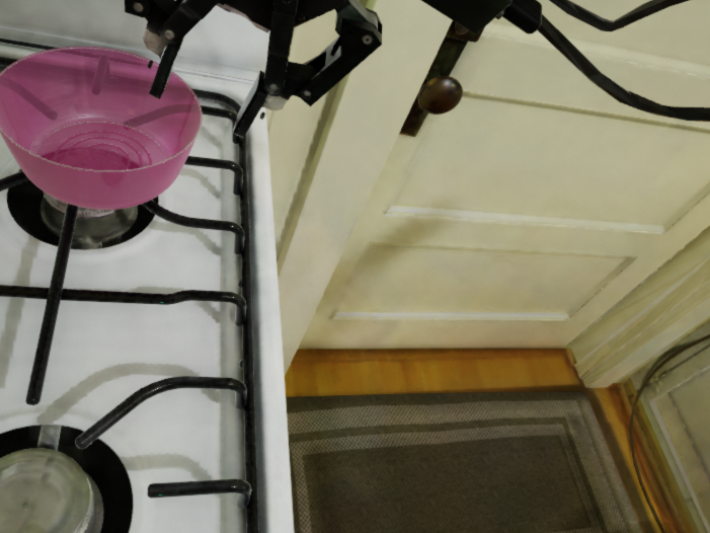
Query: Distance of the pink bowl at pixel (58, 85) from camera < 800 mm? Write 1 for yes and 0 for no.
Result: 1
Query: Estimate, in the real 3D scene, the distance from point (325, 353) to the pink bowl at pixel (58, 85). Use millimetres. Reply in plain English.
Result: Around 1119 mm, point to point.
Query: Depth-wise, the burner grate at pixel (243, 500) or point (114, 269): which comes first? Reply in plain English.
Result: Closer: the burner grate at pixel (243, 500)
